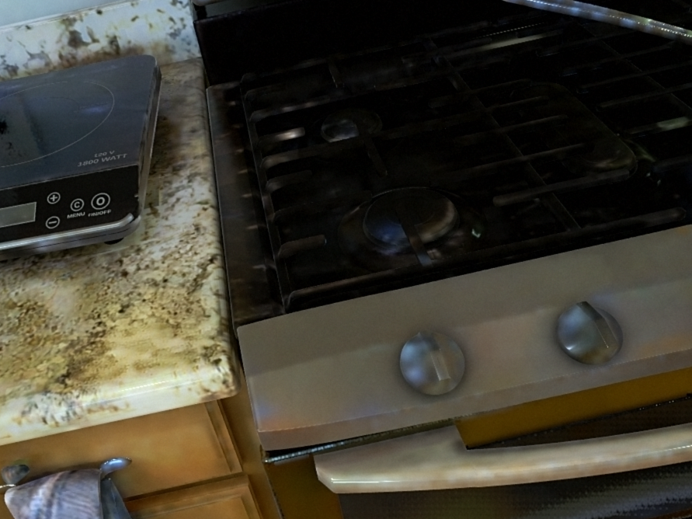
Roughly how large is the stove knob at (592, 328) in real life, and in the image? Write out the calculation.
Actual size ≈ 4.4 cm
Opposite edges: (576, 361), (602, 309)
Size in pixels = √((602 - 576)² + (361 - 309)²) = 58 px
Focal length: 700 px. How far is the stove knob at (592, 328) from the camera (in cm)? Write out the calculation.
Depth = focal length × actual size / size in pixels = 700 × 4.4 / 58 = 53.1 cm
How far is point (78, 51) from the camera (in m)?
1.01
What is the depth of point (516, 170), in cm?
73.1
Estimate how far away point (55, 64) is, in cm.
102.0
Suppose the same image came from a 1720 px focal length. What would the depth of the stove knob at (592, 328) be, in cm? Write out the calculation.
Depth = focal length × actual size / size in pixels = 1720 × 4.4 / 58 = 130.5 cm
